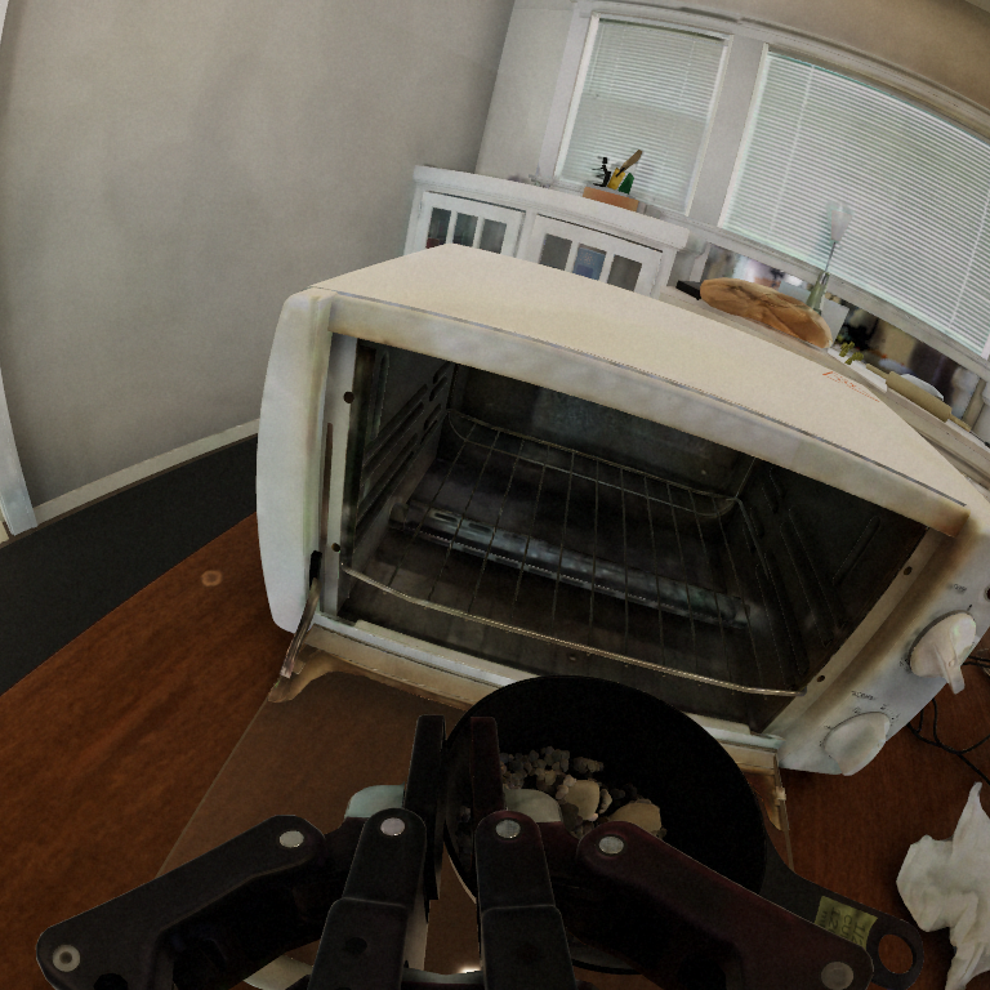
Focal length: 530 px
lateral correction for the white crumpled paper towel located at column 940, row 861 = right
the wire rack located at column 627, row 660 offset from gripper (L/R) = 7.9 cm to the right
the white crumpled paper towel located at column 940, row 861 ahead of fingertips along the approach axis = 1.8 cm
gripper advance to level with the wire rack located at column 627, row 660 = 10.6 cm
